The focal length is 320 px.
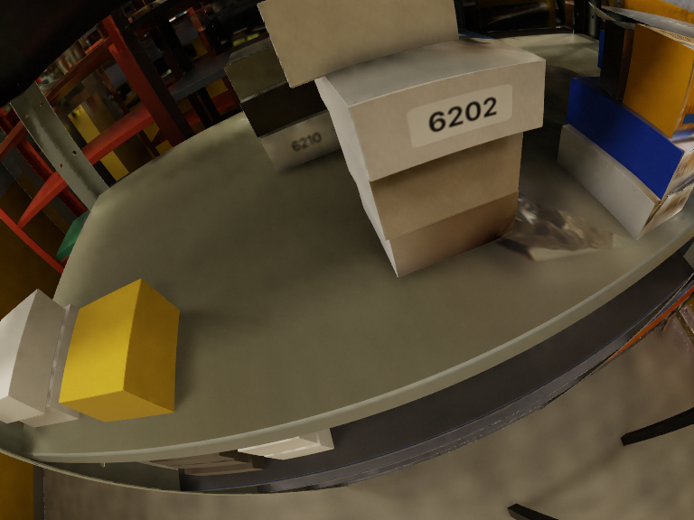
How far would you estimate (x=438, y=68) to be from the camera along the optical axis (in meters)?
0.082

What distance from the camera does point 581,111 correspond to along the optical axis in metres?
0.149

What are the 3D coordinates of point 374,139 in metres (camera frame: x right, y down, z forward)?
(0.008, -0.035, 0.086)

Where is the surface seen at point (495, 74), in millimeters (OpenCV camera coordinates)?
(45, -56, 77)

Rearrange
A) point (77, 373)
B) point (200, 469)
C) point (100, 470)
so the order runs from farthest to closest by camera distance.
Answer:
point (200, 469) > point (100, 470) > point (77, 373)

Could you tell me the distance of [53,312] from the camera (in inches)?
7.10

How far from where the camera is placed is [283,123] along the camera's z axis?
0.777 feet

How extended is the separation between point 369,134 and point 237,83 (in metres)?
0.179

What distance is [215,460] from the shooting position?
308 mm

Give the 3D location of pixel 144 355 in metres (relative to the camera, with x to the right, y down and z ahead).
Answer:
(-0.113, 0.053, 0.146)

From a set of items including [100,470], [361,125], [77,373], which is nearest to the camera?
[361,125]

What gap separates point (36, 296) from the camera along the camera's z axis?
0.166 meters

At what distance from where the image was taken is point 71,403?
0.127m

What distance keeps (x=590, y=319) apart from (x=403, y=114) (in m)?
0.451

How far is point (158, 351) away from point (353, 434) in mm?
291

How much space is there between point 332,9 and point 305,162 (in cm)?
18.6

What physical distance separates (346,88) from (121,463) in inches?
18.68

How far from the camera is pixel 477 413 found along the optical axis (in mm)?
338

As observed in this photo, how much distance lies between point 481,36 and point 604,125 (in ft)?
0.356

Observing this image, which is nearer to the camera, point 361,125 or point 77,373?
point 361,125

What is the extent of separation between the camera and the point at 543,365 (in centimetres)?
34.5

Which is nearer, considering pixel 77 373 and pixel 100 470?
pixel 77 373

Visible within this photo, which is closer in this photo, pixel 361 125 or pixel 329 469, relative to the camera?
pixel 361 125
